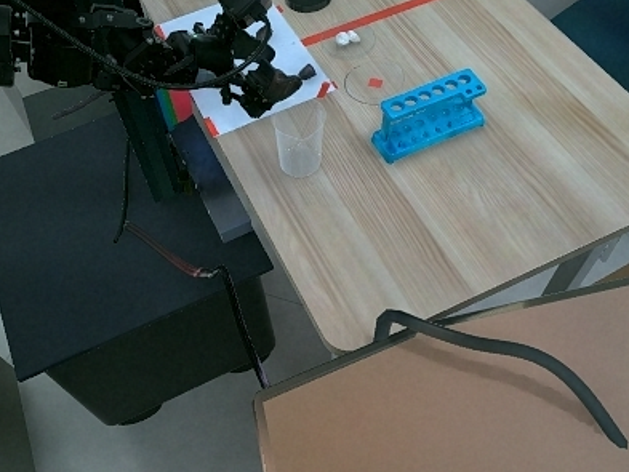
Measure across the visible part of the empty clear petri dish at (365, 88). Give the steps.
True size: about 9.7 cm
Opposite edges: (344, 80), (404, 80)
Apparent size = 404 - 344 = 60 px
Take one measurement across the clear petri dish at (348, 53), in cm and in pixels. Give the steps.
True size: about 9.5 cm
Opposite edges: (320, 40), (376, 40)
Apparent size = 376 - 320 = 56 px
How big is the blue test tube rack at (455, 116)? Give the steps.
True size: about 17.4 cm
Opposite edges: (371, 139), (486, 91)
Apparent size = sqrt((486 - 371)^2 + (139 - 91)^2) = 125 px
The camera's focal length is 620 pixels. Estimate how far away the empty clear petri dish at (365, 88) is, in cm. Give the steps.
Depth = focal length * true size / apparent size = 620 * 9.7 / 60 = 100.2 cm
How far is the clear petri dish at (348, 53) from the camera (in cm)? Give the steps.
Depth = focal length * true size / apparent size = 620 * 9.5 / 56 = 105.2 cm
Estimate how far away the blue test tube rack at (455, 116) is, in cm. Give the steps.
Depth = focal length * true size / apparent size = 620 * 17.4 / 125 = 86.3 cm
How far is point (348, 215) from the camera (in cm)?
87.7
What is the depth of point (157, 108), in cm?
101.2
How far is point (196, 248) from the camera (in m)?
1.126
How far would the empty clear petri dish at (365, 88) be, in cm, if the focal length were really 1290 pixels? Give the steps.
Depth = focal length * true size / apparent size = 1290 * 9.7 / 60 = 208.5 cm
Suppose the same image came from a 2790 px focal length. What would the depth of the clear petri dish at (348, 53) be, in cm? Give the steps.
Depth = focal length * true size / apparent size = 2790 * 9.5 / 56 = 473.3 cm
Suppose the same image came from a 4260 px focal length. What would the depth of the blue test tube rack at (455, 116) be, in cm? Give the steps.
Depth = focal length * true size / apparent size = 4260 * 17.4 / 125 = 593.0 cm
